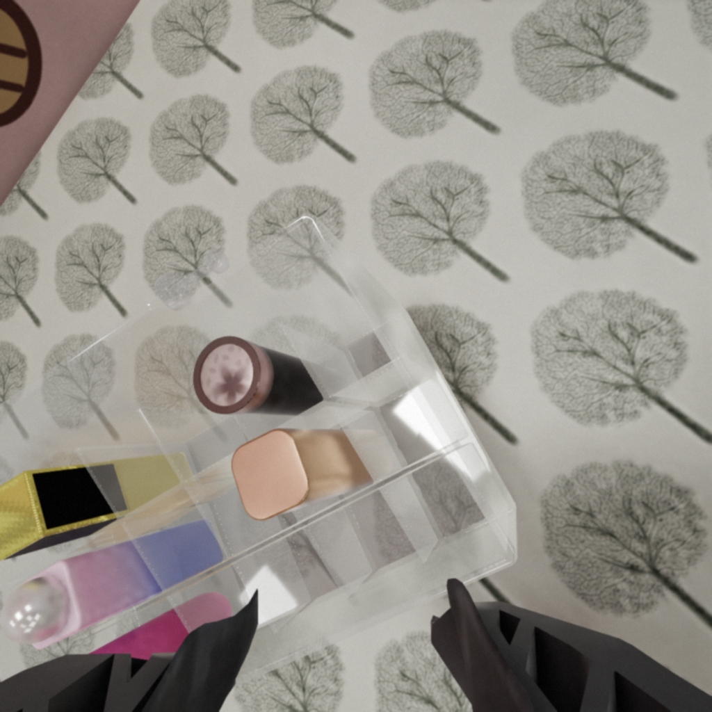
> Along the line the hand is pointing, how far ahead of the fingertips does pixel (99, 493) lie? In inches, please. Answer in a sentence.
The forward offset of pixel (99, 493) from the gripper's fingertips along the tool axis is 2.8 in.
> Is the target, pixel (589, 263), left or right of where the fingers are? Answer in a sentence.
Relative to the gripper, pixel (589, 263) is on the right.
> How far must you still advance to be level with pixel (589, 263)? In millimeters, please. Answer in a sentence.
Pixel (589, 263) lies ahead of the gripper tips, along the gripper axis, by 71 mm.
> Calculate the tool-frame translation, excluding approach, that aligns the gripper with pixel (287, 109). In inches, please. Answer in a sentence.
The alignment correction needed for pixel (287, 109) in the tool frame is 1.2 in to the left and 7.2 in up.
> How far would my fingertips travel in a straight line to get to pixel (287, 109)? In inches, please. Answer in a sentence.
Pixel (287, 109) sits 8.6 in from the gripper's fingertips.
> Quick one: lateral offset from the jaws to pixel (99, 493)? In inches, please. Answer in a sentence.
Relative to the jaws, the side-to-side position of pixel (99, 493) is 3.4 in to the left.
